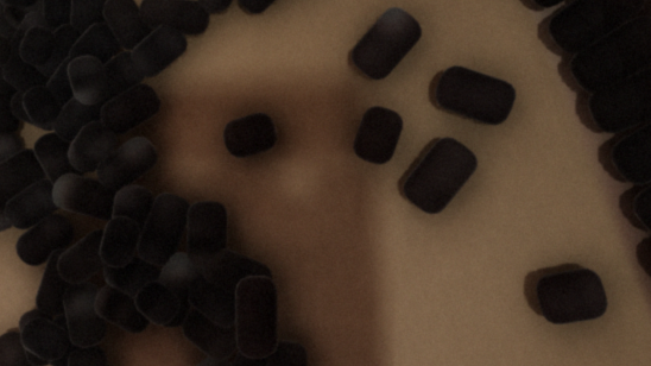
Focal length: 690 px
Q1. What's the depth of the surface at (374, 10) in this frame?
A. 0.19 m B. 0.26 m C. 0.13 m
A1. B.

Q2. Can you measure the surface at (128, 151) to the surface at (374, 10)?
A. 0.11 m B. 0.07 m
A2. A.

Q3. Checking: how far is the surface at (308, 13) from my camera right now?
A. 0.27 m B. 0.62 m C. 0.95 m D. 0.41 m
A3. A.

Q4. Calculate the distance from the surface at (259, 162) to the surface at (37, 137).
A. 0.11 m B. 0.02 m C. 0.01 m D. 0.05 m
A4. A.

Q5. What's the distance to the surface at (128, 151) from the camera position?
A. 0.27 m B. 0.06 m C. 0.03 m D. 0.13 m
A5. A.

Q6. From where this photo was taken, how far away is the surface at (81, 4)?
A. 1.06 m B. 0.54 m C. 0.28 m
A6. C.

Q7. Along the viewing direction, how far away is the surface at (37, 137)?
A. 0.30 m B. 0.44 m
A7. A.

